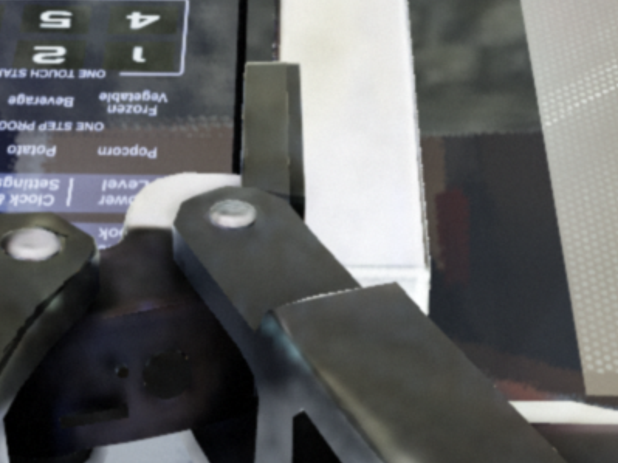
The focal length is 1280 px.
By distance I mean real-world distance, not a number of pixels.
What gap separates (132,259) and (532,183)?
15.3cm

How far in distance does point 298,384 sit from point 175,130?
0.18 metres

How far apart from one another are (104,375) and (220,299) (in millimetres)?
14

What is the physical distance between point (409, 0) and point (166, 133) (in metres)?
0.07

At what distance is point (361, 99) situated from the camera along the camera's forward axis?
226mm

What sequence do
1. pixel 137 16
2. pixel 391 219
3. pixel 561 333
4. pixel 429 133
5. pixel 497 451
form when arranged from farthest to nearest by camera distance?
pixel 137 16 > pixel 429 133 > pixel 561 333 > pixel 391 219 > pixel 497 451

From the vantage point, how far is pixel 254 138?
140mm

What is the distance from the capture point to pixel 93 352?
0.12 metres

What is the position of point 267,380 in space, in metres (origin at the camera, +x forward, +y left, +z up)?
(0.105, 0.003, -0.012)

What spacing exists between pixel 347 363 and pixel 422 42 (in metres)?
0.20

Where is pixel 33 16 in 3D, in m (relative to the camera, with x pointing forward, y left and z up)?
(0.290, 0.063, 0.049)

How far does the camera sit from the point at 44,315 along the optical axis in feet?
0.35

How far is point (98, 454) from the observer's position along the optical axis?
0.12m

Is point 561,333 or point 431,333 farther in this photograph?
point 561,333

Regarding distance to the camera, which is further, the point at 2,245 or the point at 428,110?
the point at 428,110

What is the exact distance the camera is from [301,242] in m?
0.12

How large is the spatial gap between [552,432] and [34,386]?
0.152ft

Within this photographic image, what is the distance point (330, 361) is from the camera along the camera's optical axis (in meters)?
0.10

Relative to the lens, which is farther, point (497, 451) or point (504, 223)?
point (504, 223)

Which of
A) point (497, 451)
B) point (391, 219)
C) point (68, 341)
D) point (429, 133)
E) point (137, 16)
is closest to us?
point (497, 451)

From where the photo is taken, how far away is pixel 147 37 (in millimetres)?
286

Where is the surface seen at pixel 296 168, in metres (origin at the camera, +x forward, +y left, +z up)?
(0.135, 0.001, 0.007)

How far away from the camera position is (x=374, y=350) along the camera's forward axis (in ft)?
0.32
